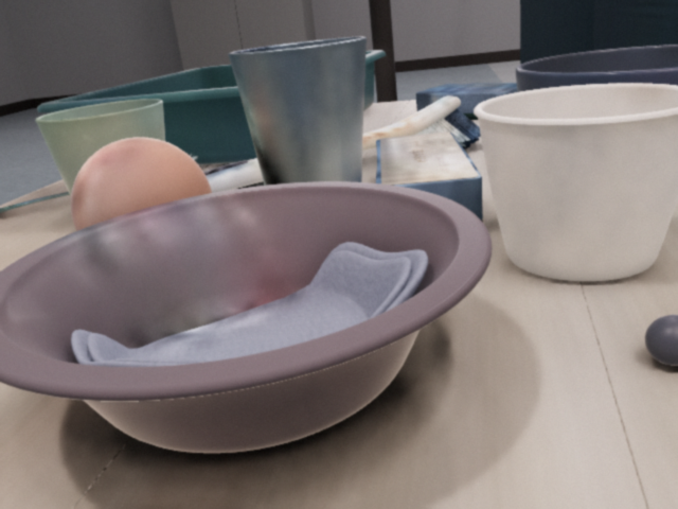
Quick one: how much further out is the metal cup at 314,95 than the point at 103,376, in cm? Approx. 15.9 cm
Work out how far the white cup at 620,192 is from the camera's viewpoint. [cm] Approx. 23.4 cm
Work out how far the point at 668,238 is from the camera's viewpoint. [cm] Approx. 29.6 cm
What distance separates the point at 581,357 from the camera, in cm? Approx. 20.8 cm
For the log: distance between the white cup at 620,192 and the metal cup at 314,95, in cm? Approx. 14.3 cm
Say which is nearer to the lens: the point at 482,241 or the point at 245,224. The point at 482,241
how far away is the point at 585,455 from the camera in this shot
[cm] Approx. 16.5 cm
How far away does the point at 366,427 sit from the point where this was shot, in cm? Approx. 18.6 cm
